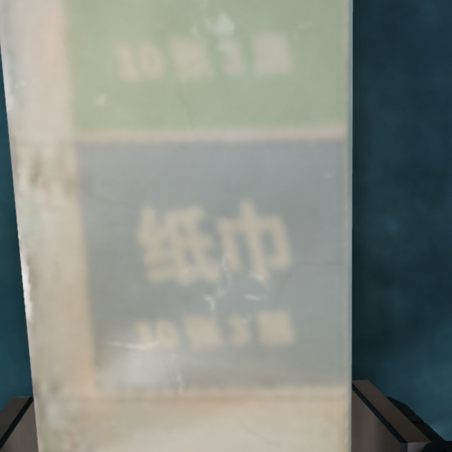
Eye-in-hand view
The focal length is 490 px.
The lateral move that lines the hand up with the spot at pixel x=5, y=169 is 5.6 cm to the left.
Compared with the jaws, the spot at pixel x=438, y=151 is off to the right.
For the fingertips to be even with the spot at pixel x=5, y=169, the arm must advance 1.2 cm.
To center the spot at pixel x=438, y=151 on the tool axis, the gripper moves 7.7 cm to the right and 7.7 cm up.
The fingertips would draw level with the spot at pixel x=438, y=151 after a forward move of 1.4 cm.
